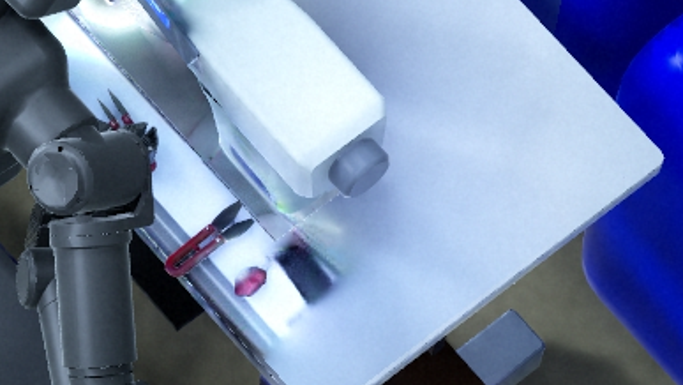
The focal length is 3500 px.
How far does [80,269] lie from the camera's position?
395.4 cm

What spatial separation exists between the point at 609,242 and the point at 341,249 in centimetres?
69.6

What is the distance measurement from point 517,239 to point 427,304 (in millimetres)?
150

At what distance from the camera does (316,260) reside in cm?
446.9

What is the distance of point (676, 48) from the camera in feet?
15.173

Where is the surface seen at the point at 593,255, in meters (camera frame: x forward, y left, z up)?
(5.151, -0.371, -0.092)

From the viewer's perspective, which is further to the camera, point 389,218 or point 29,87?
point 389,218

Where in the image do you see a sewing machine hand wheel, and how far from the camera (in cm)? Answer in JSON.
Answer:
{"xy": [348, 170], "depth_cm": 428.6}

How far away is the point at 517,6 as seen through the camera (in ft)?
15.211

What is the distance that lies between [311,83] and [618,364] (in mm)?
1163

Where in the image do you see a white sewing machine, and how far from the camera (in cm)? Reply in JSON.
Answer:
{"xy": [244, 126], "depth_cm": 436.2}

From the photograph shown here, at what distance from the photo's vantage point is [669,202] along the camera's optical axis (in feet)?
15.681

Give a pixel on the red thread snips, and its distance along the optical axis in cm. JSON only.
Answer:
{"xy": [200, 255], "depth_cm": 445.0}

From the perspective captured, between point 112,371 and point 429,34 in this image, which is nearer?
point 112,371

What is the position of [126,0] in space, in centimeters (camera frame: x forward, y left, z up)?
(460.5, 28.3, 25.2)

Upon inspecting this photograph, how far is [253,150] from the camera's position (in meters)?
4.404

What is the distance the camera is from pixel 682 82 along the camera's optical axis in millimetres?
4612

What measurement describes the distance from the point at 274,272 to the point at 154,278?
787mm

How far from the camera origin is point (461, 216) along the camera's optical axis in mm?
4506
